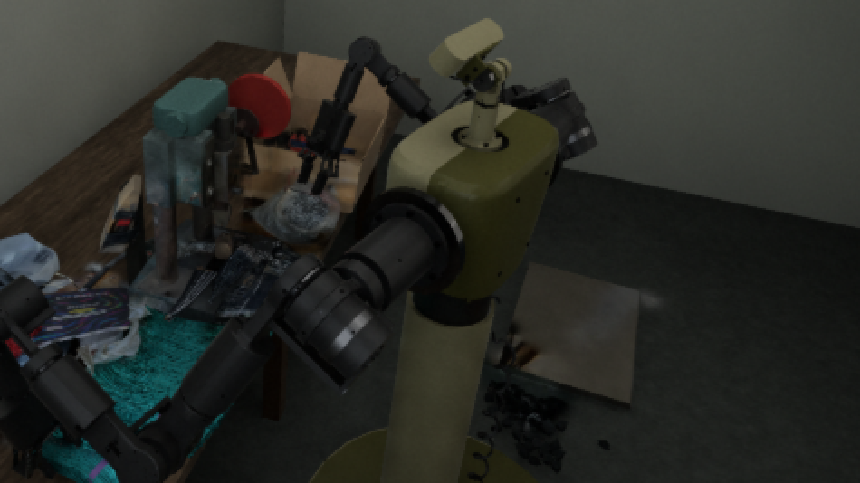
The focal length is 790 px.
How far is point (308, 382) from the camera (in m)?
2.48
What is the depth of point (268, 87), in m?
1.64
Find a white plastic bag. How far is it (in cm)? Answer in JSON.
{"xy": [87, 350], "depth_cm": 146.8}
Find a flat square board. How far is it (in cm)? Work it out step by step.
Location: (596, 328)
Opposite edges: (512, 316), (635, 350)
Size in pixels = sqrt((635 - 512)**2 + (350 - 316)**2) = 128 px
True size ~ 42.3 cm
Distance from the camera = focal length * true size / size in pixels = 790 * 42.3 / 128 = 261.1 cm
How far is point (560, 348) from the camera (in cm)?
265.8
